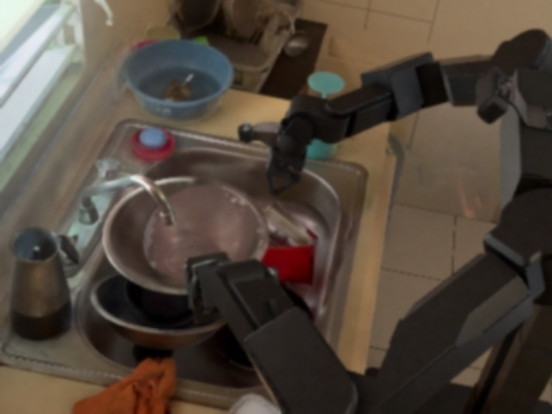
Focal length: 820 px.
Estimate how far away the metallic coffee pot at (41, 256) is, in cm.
135.1
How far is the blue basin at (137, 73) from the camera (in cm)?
172.9
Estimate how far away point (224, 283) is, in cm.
110.2
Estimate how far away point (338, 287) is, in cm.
151.9
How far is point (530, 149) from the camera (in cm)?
114.8
